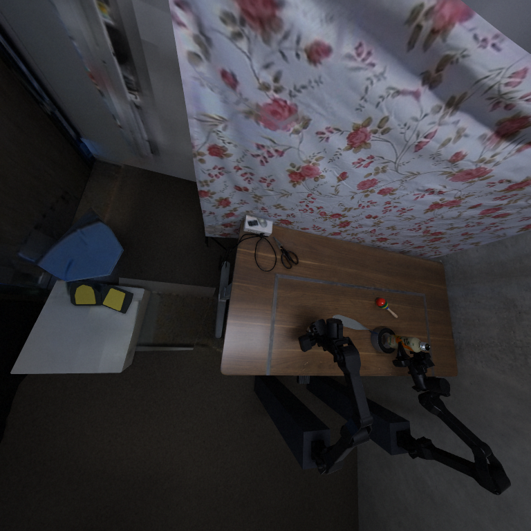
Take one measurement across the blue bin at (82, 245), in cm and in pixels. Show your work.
Physical size ≈ 32.2 cm
Opposite edges: (63, 235), (102, 276)
Apparent size = √((102 - 63)² + (276 - 235)²) = 57 px
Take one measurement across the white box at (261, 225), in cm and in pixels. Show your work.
Physical size ≈ 14.5 cm
Opposite edges: (244, 222), (272, 228)
Apparent size = √((272 - 244)² + (228 - 222)²) = 29 px
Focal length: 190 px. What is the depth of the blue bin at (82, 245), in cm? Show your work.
Distance from the camera = focal length · physical size / apparent size = 190 · 32.2 / 57 = 107.3 cm
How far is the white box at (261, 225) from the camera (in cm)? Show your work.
Distance from the camera = focal length · physical size / apparent size = 190 · 14.5 / 29 = 95.0 cm
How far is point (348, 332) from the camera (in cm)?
104.8
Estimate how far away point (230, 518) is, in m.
1.428
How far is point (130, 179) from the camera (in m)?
1.698
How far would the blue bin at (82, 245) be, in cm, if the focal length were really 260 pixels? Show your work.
Distance from the camera = focal length · physical size / apparent size = 260 · 32.2 / 57 = 146.9 cm
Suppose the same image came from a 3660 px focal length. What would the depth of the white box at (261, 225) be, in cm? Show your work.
Distance from the camera = focal length · physical size / apparent size = 3660 · 14.5 / 29 = 1830.0 cm
